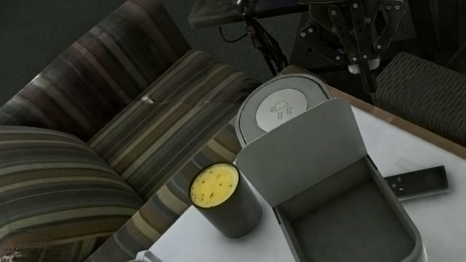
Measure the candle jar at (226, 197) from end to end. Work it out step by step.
Physical span ≈ 12.9 cm
Edge pixels: (199, 170), (256, 227)
Span in the image = √((256 − 199)² + (227 − 170)²) = 81 px
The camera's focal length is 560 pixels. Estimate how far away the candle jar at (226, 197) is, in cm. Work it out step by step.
Depth = focal length × physical span / span in the image = 560 × 12.9 / 81 = 89.2 cm
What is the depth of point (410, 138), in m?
0.909
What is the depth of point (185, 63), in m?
1.696
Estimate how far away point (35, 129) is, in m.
1.457
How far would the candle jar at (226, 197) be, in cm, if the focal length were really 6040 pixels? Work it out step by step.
Depth = focal length × physical span / span in the image = 6040 × 12.9 / 81 = 961.9 cm
